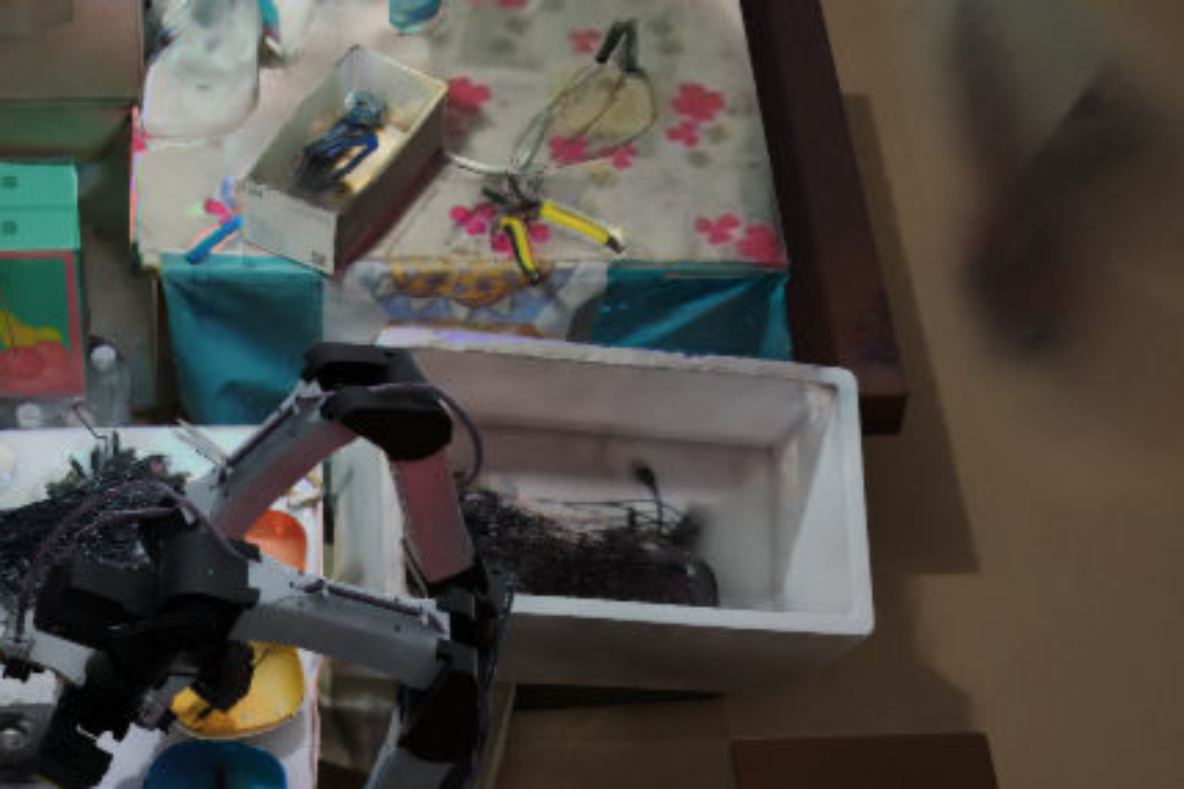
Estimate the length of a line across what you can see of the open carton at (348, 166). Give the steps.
True size ≈ 15.5 cm
Edge pixels: (288, 118), (394, 203)
Size in the image = √((394 - 288)² + (203 - 118)²) = 136 px
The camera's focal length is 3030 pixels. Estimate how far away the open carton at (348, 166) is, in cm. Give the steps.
Depth = focal length × true size / size in the image = 3030 × 15.5 / 136 = 345.3 cm
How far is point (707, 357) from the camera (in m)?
3.45
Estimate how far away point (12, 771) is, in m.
2.94
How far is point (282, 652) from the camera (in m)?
3.07
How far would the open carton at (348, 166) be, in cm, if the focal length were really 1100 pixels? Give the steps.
Depth = focal length × true size / size in the image = 1100 × 15.5 / 136 = 125.4 cm
